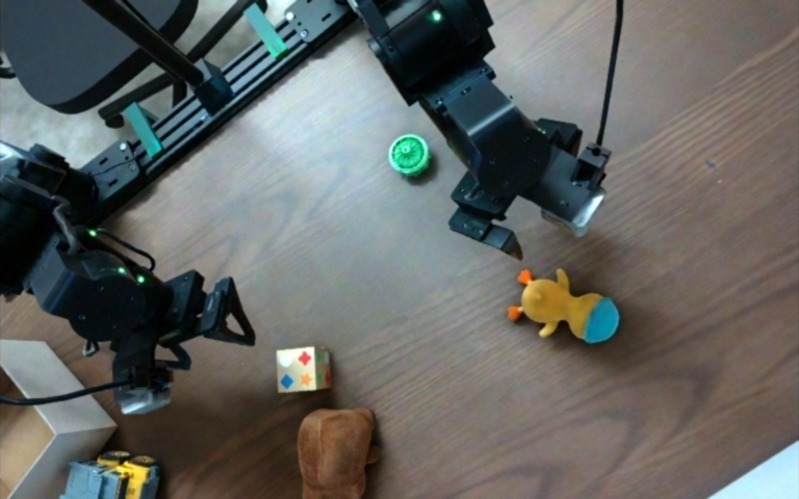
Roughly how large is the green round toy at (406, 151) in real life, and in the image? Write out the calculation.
True size ≈ 5.3 cm
Opposite edges: (395, 140), (424, 169)
Size in pixels = √((424 − 395)² + (169 − 140)²) = 41 px
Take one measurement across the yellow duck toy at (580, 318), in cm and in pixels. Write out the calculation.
True size ≈ 10.1 cm
Opposite edges: (525, 288), (610, 335)
Size in pixels = √((610 − 525)² + (335 − 288)²) = 97 px
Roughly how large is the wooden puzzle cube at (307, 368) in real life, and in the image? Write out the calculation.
True size ≈ 6.4 cm
Opposite edges: (277, 370), (329, 368)
Size in pixels = √((329 − 277)² + (370 − 368)²) = 52 px
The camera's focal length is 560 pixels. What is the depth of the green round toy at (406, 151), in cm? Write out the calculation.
Distance from the camera = focal length × true size ÷ size in pixels = 560 × 5.3 ÷ 41 = 72.4 cm
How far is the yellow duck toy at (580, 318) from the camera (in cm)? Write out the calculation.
Distance from the camera = focal length × true size ÷ size in pixels = 560 × 10.1 ÷ 97 = 58.3 cm
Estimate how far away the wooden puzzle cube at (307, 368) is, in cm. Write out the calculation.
Distance from the camera = focal length × true size ÷ size in pixels = 560 × 6.4 ÷ 52 = 68.9 cm
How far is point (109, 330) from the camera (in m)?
0.442
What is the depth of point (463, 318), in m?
0.671
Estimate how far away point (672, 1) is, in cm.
68.0
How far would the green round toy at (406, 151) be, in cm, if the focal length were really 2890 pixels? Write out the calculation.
Distance from the camera = focal length × true size ÷ size in pixels = 2890 × 5.3 ÷ 41 = 373.6 cm
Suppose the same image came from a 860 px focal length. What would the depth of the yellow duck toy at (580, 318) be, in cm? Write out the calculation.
Distance from the camera = focal length × true size ÷ size in pixels = 860 × 10.1 ÷ 97 = 89.5 cm
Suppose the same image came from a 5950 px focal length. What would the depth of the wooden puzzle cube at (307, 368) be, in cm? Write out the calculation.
Distance from the camera = focal length × true size ÷ size in pixels = 5950 × 6.4 ÷ 52 = 732.3 cm
